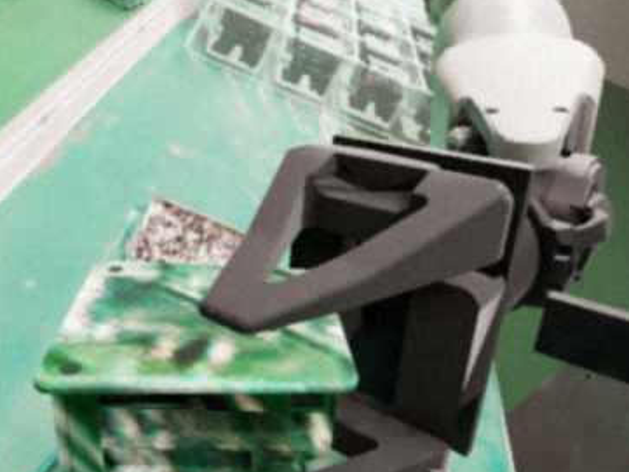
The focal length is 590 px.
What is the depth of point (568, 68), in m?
0.317
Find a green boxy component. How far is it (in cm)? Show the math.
Pixel: (173, 411)
Opposite edges: (56, 428), (335, 403)
Apparent span = √((335 - 56)² + (428 - 403)²) = 280 px
True span ≈ 5.5 cm
Distance from the camera = focal length · true span / apparent span = 590 · 5.5 / 280 = 11.6 cm
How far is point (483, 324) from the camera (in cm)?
17.5
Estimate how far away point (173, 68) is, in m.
0.667
